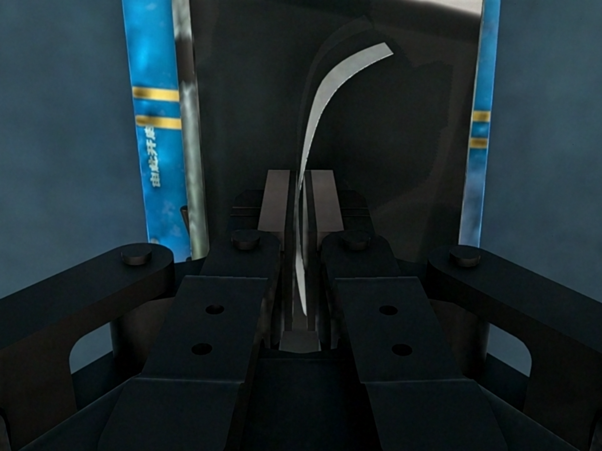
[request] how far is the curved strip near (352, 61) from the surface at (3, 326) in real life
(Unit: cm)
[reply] The segment joining the surface at (3, 326) and the curved strip near (352, 61) has a length of 8.9 cm.
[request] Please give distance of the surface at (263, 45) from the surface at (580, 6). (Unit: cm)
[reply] From the surface at (263, 45) to the surface at (580, 6) it is 11.0 cm.
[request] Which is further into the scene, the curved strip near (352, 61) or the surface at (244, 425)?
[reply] As for the curved strip near (352, 61) and the surface at (244, 425), the farther away is the curved strip near (352, 61).
